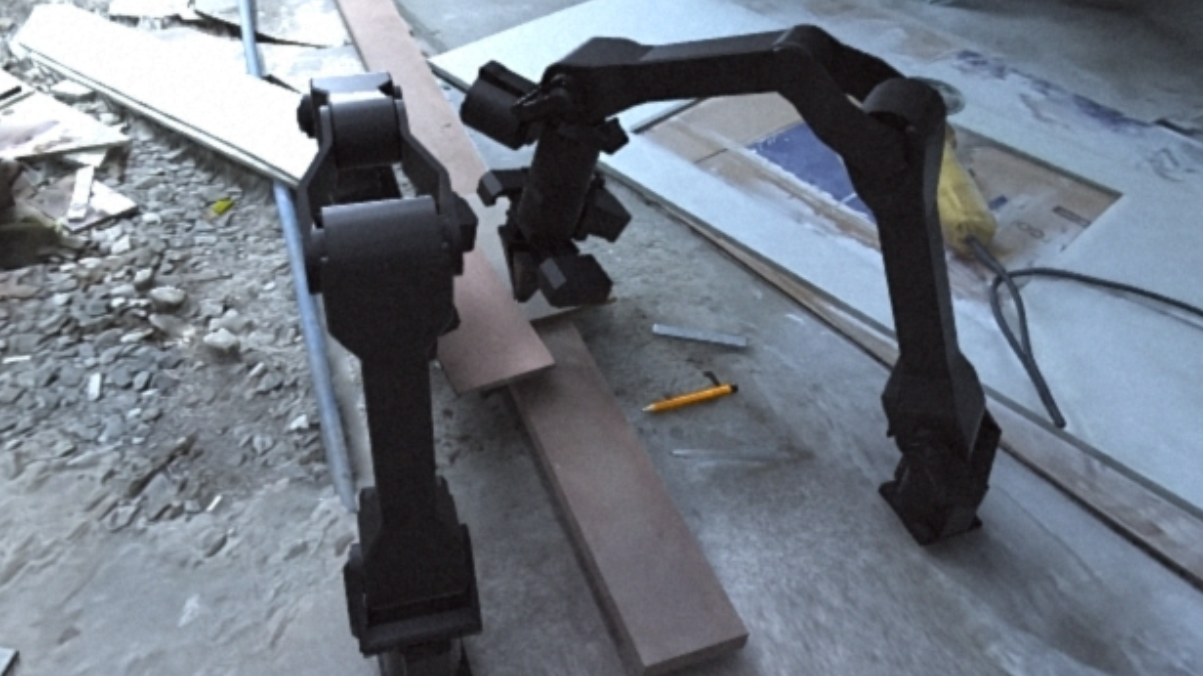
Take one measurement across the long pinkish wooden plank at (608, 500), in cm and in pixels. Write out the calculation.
Real span ≈ 9.1 cm
Endpoints: (568, 521), (660, 475)
Span in pixels = √((660 − 568)² + (521 − 475)²) = 103 px
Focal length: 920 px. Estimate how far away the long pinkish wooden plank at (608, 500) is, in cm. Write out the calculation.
Distance from the camera = focal length × real span ÷ span in pixels = 920 × 9.1 ÷ 103 = 81.3 cm
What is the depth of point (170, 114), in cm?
126.8
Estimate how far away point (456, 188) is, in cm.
113.9
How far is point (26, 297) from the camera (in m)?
1.027
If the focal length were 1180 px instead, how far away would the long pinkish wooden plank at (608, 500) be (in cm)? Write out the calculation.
Distance from the camera = focal length × real span ÷ span in pixels = 1180 × 9.1 ÷ 103 = 104.3 cm
